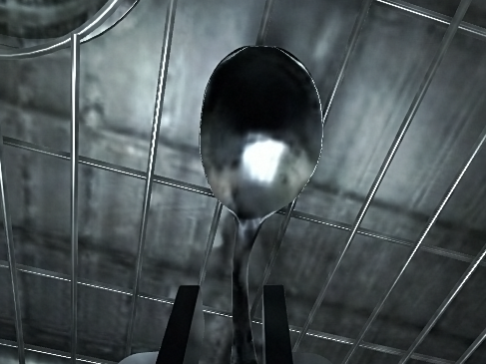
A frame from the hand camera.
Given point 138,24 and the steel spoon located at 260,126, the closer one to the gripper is the steel spoon.
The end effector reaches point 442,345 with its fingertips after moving four inches right, three inches down and two inches forward.
